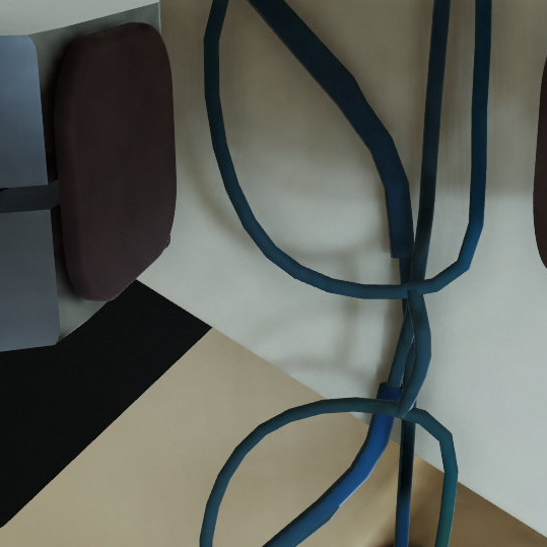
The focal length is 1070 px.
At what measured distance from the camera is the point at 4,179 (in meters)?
0.11

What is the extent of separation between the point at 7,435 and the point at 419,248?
63.9cm

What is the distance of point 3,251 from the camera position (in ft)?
0.37

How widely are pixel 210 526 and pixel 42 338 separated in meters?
0.07

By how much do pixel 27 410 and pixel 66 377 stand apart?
3.9 centimetres

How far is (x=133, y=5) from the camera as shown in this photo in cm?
13.5

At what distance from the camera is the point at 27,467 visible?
0.77 meters

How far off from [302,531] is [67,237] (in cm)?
9.5

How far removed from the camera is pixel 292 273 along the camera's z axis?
16.3cm

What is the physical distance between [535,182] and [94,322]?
60.8 cm

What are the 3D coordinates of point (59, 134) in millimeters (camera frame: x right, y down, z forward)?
(-22, -14, 112)

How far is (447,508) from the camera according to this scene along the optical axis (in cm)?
17.1

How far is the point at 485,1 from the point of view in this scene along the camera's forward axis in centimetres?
14.3

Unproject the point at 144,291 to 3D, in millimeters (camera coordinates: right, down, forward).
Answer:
(-85, 12, 713)

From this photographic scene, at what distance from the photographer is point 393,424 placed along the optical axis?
7.21 inches

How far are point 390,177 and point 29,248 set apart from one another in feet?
0.23

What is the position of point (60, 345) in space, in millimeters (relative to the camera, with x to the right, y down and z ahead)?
(-143, 49, 733)

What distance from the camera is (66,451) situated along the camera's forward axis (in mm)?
760
